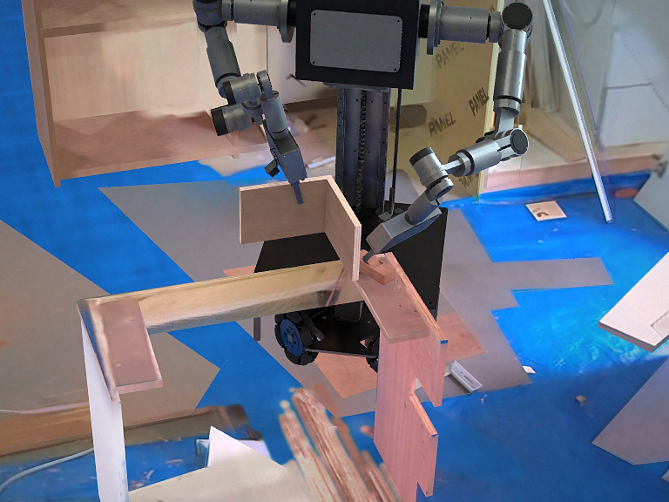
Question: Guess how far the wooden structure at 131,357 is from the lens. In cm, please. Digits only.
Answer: 257

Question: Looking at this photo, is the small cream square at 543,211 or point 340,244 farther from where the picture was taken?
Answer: small cream square at 543,211

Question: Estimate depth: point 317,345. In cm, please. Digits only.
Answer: 334

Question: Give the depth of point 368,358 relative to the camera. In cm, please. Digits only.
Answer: 339

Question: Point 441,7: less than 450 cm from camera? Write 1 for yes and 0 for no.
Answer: 1

